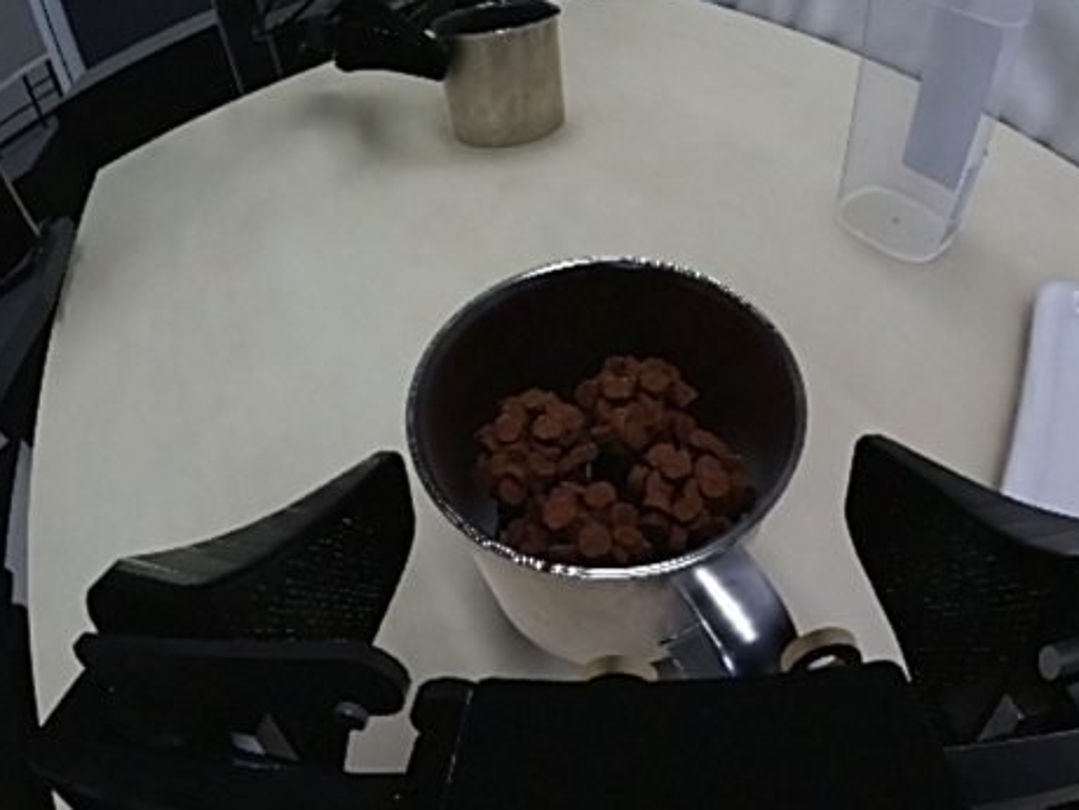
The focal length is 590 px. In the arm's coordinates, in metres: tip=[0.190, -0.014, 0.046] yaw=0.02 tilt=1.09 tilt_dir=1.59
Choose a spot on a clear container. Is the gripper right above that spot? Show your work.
Clear container: pixel (913, 116)
Spot straight below the gripper: (634, 508)
Offset right in the image ≈ 0.127 m
Offset up in the image ≈ 0.158 m
Image right, in the arm's axes = (cos(yaw), sin(yaw)) = (cos(0.02), sin(0.02)) = (1.000, 0.020)
Image up, in the arm's axes = (-sin(yaw), cos(yaw)) = (-0.020, 1.000)
Move = offset right × image right + offset up × image up = 0.127 × (1.000, 0.020) + 0.158 × (-0.020, 1.000) = (0.124, 0.161) m
Goal = tip + move = (0.190, -0.014) + (0.124, 0.161) = (0.314, 0.147) m
Length of the move = √(0.124² + 0.161²) = 0.203 m
Lined up (within 0.02 m)? 0.203 ≥ 0.02, so no
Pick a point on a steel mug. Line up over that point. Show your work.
Steel mug: pixel (500, 50)
Spot straight below the gripper: (634, 508)
Offset right in the image ≈ -0.065 m
Offset up in the image ≈ 0.272 m
Image right, in the arm's axes = (cos(yaw), sin(yaw)) = (cos(0.02), sin(0.02)) = (1.000, 0.020)
Image up, in the arm's axes = (-sin(yaw), cos(yaw)) = (-0.020, 1.000)
Move = offset right × image right + offset up × image up = -0.065 × (1.000, 0.020) + 0.272 × (-0.020, 1.000) = (-0.070, 0.271) m
Goal = tip + move = (0.190, -0.014) + (-0.070, 0.271) = (0.120, 0.257) m
Length of the move = √((-0.070)² + 0.271²) = 0.280 m
Lined up before the move (within 0.02 m)? 0.280 ≥ 0.02, so no
